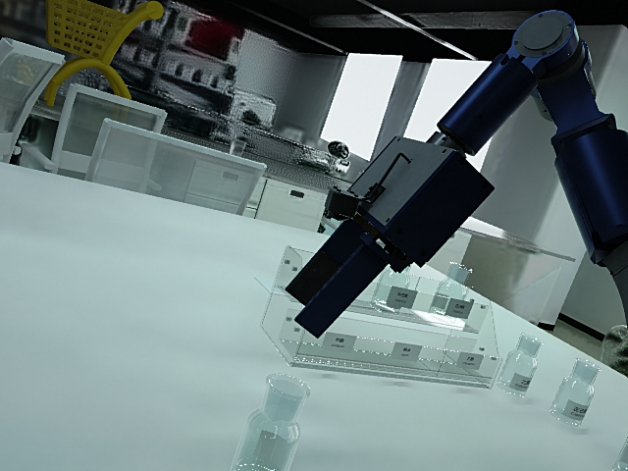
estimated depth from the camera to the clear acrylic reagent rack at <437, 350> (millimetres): 777
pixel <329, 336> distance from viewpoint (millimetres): 695
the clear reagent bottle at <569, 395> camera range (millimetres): 799
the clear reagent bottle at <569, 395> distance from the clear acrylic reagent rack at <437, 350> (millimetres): 206
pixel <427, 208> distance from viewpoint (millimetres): 421
